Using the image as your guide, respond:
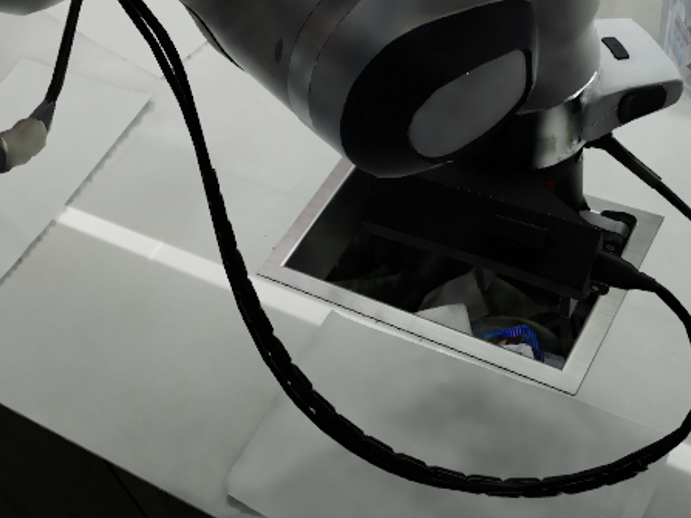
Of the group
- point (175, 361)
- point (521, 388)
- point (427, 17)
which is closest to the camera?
point (427, 17)

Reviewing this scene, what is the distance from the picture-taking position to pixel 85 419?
0.802 meters

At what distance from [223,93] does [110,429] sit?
0.392 m

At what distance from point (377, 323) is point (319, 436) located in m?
0.112

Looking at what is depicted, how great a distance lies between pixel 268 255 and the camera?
34.61 inches

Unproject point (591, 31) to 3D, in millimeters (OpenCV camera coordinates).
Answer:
(129, -119, 527)

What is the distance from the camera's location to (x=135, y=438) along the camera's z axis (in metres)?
0.784

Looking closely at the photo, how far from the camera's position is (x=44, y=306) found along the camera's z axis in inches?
34.82

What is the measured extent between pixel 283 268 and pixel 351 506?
0.234 metres

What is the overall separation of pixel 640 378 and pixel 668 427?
0.142ft

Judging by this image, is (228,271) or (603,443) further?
(603,443)

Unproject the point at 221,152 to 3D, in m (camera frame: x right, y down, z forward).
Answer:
(-0.122, -0.105, 0.972)

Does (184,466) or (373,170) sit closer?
(373,170)

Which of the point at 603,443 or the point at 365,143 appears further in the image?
the point at 603,443

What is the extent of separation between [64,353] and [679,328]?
50.2 centimetres

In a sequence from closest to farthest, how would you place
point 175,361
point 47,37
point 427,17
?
point 427,17 → point 175,361 → point 47,37

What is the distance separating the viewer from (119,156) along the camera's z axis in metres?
0.992

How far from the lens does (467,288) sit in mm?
1085

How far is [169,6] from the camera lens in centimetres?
113.5

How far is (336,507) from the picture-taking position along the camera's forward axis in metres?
0.716

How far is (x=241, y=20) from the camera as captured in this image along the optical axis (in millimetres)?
506

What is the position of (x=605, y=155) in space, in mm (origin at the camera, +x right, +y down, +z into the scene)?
(228, -91, 888)

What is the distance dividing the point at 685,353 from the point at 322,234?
33.0 cm
